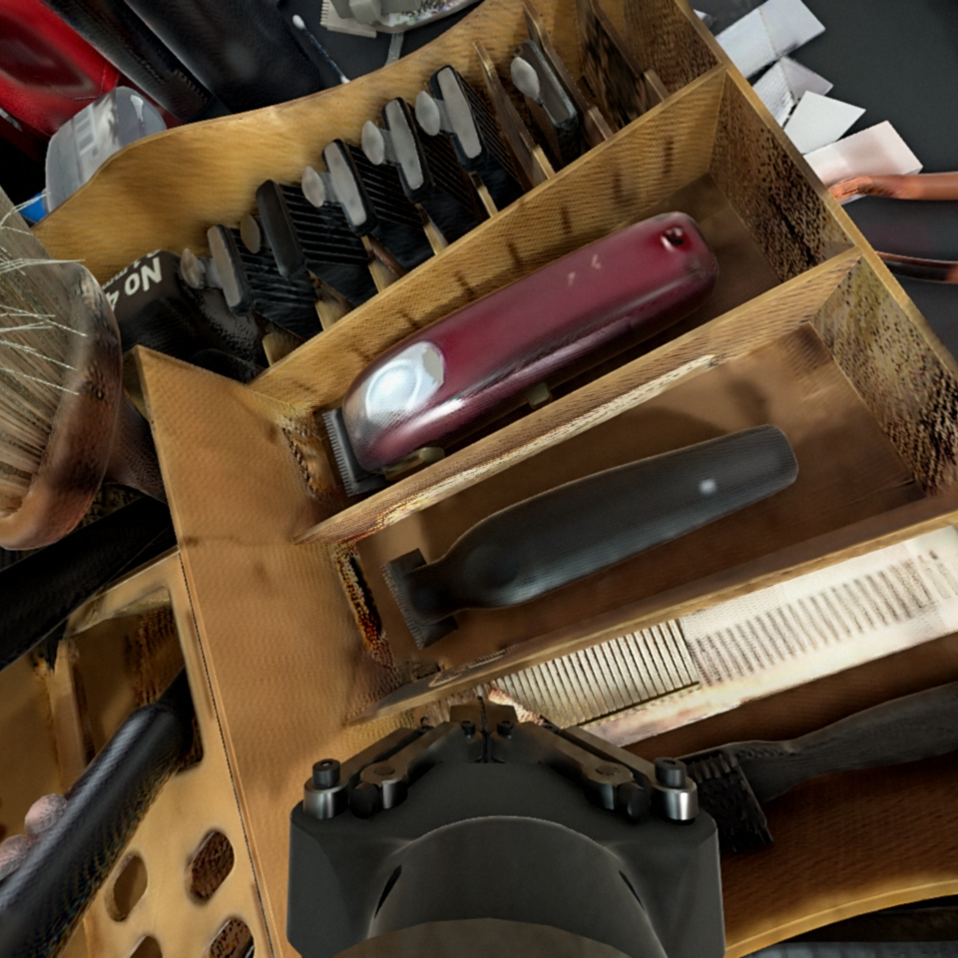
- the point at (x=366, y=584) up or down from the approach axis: up
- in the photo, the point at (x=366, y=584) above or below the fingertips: above
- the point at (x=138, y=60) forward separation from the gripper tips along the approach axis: 2.8 cm
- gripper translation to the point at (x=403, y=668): 3.6 cm left, then 1.0 cm up, then 1.6 cm forward
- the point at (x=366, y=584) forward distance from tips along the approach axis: 2.0 cm
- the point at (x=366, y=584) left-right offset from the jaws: 5.6 cm left
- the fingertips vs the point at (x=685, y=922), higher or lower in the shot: higher
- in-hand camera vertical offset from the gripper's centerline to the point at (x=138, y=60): 37.0 cm up
